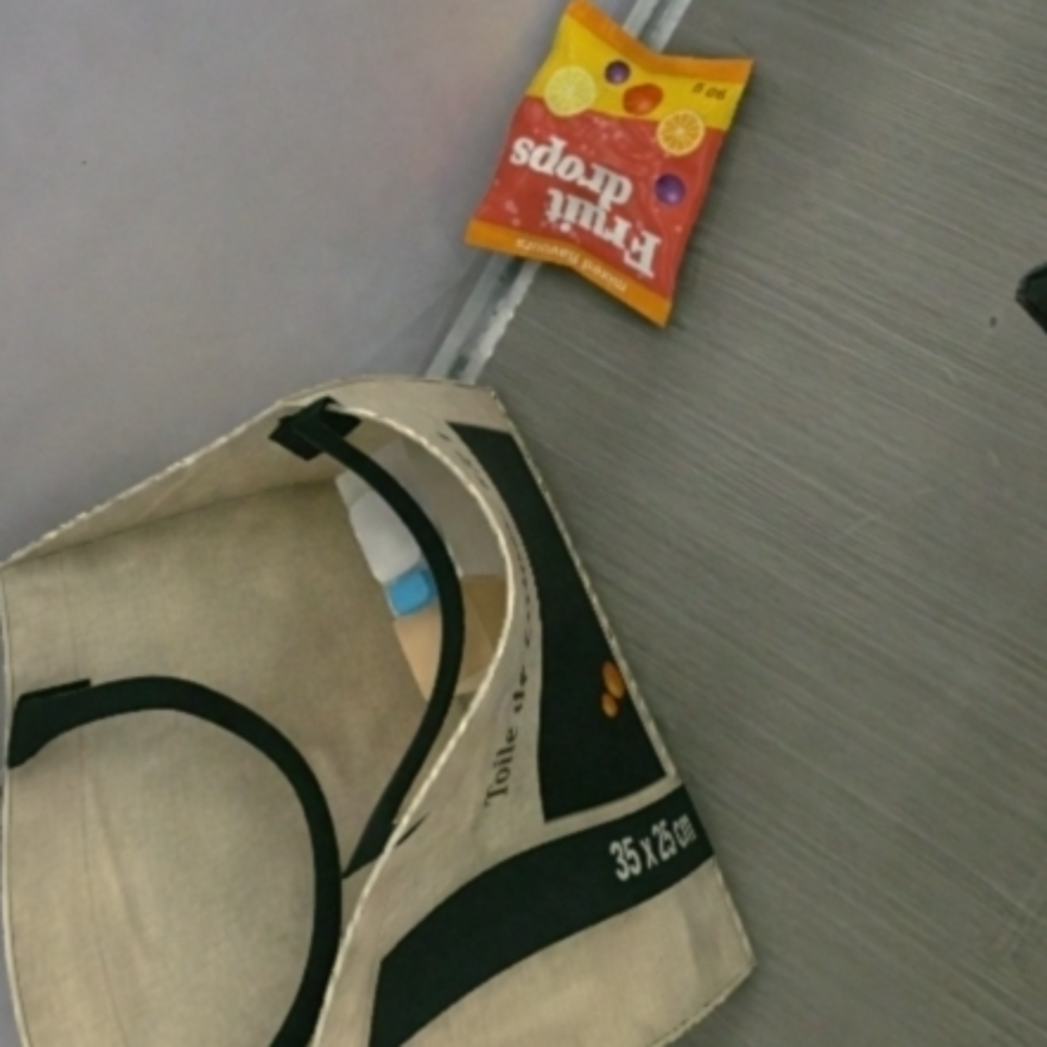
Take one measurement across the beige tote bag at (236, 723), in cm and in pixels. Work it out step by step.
Real size ≈ 29.8 cm
Edges: (5, 729), (650, 714)
Size in the image = √((650 - 5)² + (729 - 714)²) = 645 px
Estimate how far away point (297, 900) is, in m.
0.508
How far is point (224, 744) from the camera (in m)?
0.517
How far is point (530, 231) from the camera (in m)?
0.671
